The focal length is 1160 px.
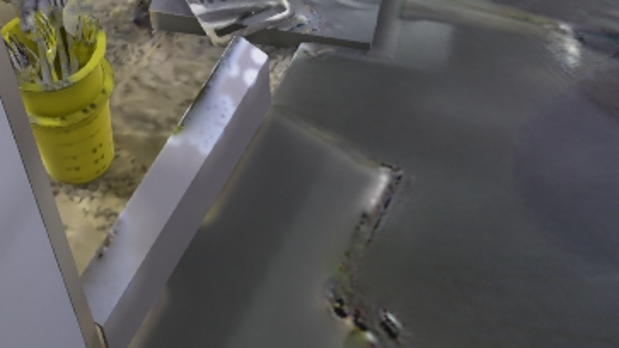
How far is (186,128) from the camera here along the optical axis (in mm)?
1243

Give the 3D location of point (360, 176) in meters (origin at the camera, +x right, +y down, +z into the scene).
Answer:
(0.059, 0.003, 1.335)

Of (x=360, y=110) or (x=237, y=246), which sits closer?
(x=237, y=246)

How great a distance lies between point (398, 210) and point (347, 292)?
0.396ft

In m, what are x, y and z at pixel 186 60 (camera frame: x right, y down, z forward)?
(-0.154, -0.143, 1.459)

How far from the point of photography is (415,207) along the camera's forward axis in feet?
4.297

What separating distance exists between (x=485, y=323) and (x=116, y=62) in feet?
1.871

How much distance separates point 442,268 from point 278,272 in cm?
17.8

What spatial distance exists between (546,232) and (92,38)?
53.9cm

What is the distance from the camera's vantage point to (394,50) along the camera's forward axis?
1.446 meters

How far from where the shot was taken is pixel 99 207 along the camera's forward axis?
1.331 m

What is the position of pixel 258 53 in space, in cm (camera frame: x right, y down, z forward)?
(-5.8, -13.7, 131.9)

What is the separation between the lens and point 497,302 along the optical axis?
1239mm

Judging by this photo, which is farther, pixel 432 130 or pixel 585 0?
pixel 585 0

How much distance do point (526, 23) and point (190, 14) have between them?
1.396 feet

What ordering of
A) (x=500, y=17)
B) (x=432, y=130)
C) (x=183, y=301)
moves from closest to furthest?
(x=183, y=301), (x=432, y=130), (x=500, y=17)

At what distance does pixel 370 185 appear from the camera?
132.8cm

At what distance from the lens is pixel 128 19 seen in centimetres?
150.0

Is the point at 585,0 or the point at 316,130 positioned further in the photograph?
the point at 585,0

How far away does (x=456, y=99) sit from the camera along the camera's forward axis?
4.593ft

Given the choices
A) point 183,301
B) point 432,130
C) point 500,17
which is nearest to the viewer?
point 183,301

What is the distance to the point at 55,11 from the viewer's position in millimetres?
1224

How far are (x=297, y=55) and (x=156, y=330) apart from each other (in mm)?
408
